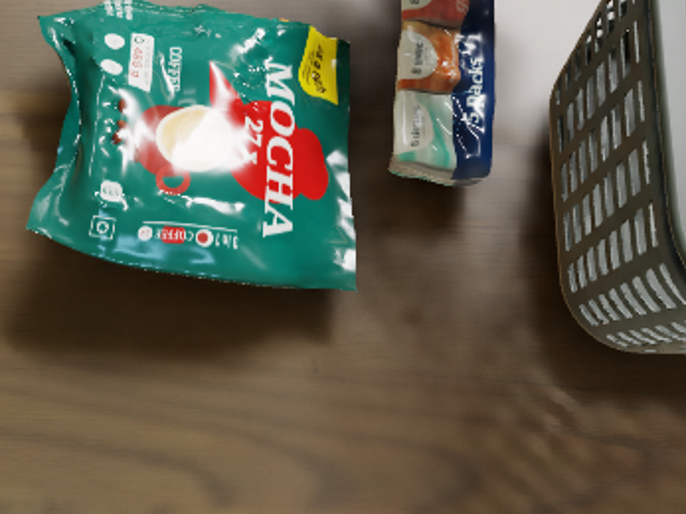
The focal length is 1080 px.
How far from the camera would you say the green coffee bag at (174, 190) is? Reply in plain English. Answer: Close to 67.7 centimeters.
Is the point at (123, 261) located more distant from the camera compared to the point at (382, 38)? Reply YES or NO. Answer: NO.
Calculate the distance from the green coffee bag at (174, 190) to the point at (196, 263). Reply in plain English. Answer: Roughly 4.8 centimeters.
